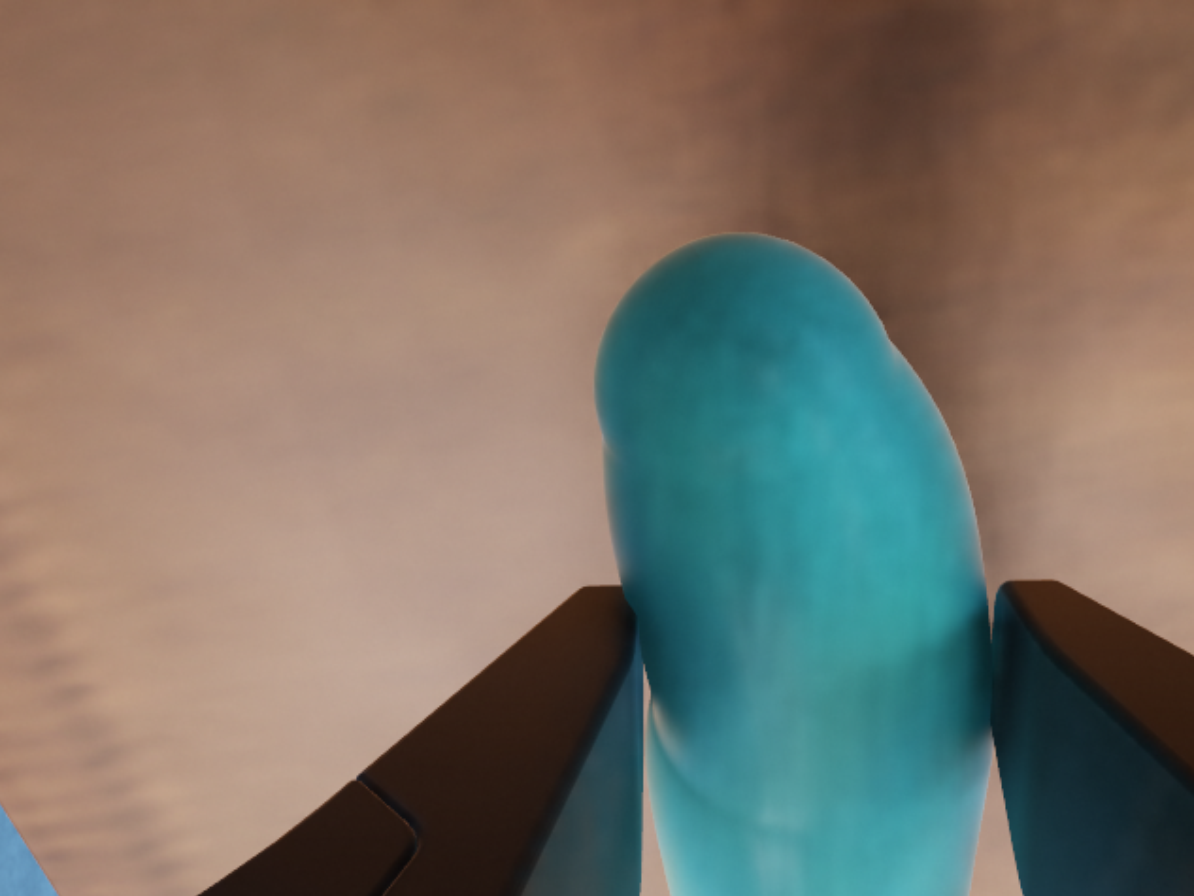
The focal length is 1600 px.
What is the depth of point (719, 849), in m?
0.109
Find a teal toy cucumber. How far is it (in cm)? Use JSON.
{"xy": [796, 398], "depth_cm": 8.9}
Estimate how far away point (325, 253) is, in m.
0.132
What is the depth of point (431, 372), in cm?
13.8
